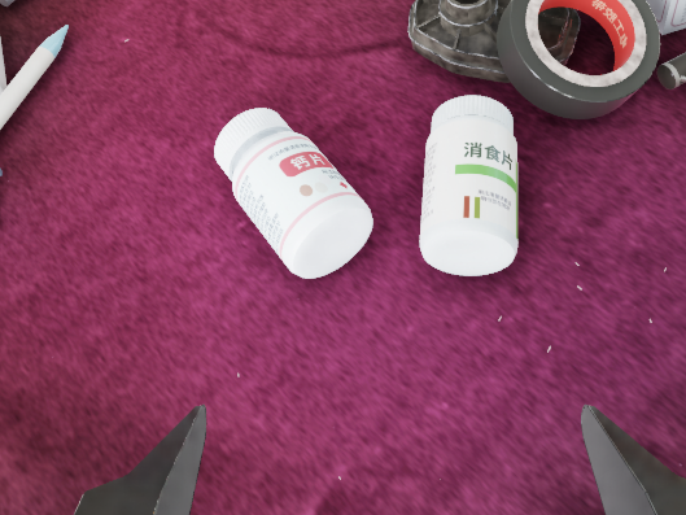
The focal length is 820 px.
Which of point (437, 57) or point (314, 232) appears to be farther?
point (437, 57)

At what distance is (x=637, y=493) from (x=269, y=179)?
0.185m

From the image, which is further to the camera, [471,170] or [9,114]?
[9,114]

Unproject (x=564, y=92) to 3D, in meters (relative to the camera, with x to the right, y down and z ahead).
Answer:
(0.083, -0.062, 0.304)

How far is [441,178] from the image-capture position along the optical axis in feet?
0.927

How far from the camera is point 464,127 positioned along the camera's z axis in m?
0.288

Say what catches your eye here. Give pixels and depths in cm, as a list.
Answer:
- white medicine bottle [486,152]: 28.3 cm

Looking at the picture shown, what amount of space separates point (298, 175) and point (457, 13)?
10.6 cm

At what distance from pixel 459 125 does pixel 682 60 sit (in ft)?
0.336

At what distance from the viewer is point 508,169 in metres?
0.285

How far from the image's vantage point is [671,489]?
12.8cm

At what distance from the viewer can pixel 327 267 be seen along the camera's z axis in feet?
0.983

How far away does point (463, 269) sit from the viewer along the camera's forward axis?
29.2cm

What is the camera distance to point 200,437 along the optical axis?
15.9cm

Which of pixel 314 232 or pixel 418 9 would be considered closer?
pixel 314 232

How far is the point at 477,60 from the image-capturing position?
334 millimetres

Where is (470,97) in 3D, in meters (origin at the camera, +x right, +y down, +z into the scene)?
(0.046, -0.058, 0.297)
